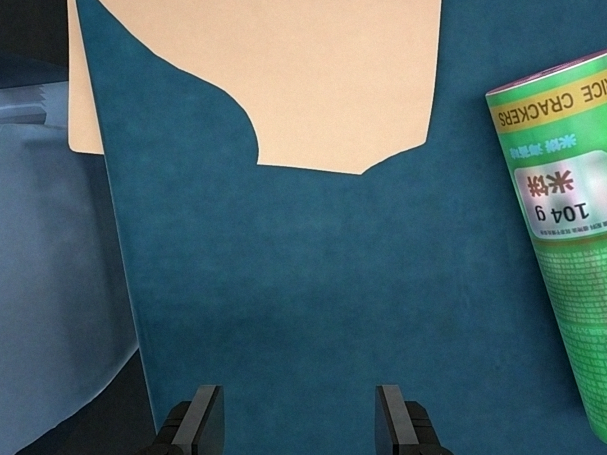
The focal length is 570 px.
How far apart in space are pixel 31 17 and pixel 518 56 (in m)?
0.477

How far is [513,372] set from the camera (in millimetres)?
346

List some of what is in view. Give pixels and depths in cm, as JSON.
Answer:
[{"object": "green canister", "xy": [580, 169], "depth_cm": 26.3}]

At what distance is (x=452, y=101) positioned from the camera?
0.320 m

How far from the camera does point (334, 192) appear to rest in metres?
0.330

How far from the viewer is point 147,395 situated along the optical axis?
2.580ft

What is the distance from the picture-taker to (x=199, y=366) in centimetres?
34.8

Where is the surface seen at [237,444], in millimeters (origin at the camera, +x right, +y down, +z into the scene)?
(-40, 134, 356)

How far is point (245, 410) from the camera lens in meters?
0.353

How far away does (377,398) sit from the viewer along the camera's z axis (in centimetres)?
17.5

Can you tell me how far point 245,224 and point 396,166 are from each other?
0.093 metres

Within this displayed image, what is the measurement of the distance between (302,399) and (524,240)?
0.163 m

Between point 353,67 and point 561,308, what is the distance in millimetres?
170

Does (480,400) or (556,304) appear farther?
(480,400)

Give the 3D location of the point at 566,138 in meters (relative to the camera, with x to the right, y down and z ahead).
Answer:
(0.121, -0.041, 0.261)

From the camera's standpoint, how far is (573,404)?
13.73 inches

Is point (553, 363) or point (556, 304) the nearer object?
point (556, 304)

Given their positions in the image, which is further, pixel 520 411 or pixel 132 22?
pixel 520 411
